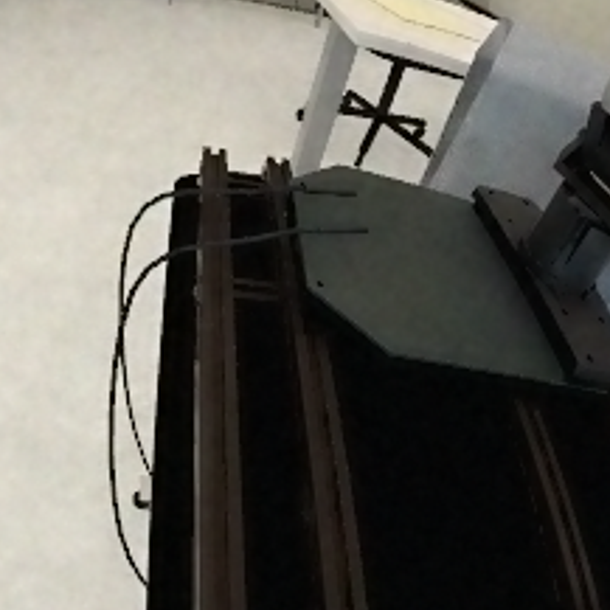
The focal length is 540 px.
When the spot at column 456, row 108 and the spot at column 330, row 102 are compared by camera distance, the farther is the spot at column 330, row 102.
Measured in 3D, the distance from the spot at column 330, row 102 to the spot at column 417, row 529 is 115.8 cm.
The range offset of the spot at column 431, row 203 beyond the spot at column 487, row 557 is 14.8 cm.
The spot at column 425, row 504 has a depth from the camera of 30.4 cm.
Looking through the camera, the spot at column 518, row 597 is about 27.5 cm away.
